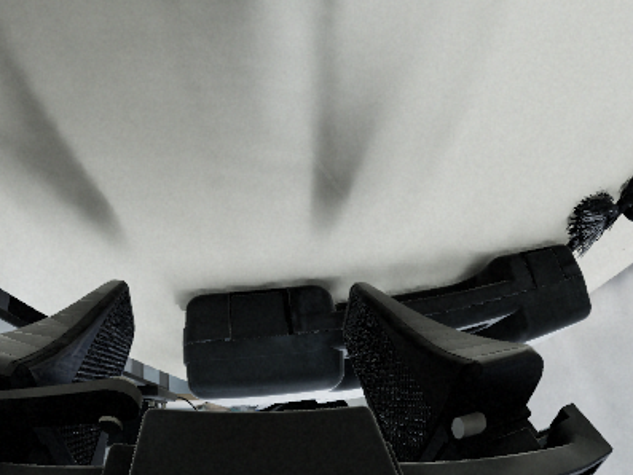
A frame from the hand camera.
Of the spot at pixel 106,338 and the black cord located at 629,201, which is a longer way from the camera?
the black cord located at 629,201
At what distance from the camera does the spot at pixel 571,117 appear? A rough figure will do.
0.11 metres
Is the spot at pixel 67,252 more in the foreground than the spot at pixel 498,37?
no
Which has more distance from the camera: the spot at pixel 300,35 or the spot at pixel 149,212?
the spot at pixel 149,212
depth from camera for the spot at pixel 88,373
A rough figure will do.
0.07 metres
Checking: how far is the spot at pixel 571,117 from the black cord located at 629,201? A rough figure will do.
0.11 metres
